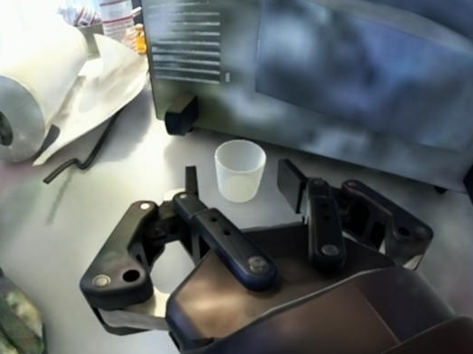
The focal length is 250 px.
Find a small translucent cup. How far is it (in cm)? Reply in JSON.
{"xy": [235, 174], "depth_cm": 18.0}
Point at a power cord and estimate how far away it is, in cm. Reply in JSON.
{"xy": [115, 115], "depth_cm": 31.6}
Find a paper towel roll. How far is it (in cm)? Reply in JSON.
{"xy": [16, 108], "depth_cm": 21.6}
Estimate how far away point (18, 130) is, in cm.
23.4
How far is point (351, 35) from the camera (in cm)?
12.0
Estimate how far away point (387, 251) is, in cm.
8.0
